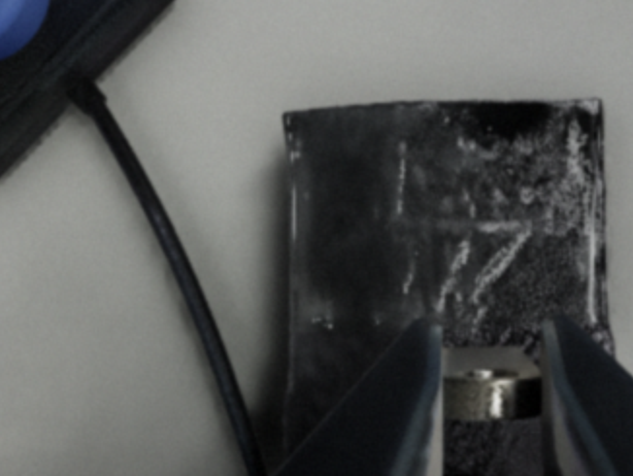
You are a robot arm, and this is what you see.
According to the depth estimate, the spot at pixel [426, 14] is 0.251 m from the camera.
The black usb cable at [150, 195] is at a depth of 0.253 m.
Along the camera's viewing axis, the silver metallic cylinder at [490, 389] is 0.118 m out.
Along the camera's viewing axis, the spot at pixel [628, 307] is 0.233 m out.
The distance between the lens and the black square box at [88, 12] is 0.250 m.
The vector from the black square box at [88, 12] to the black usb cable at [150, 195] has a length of 0.043 m.
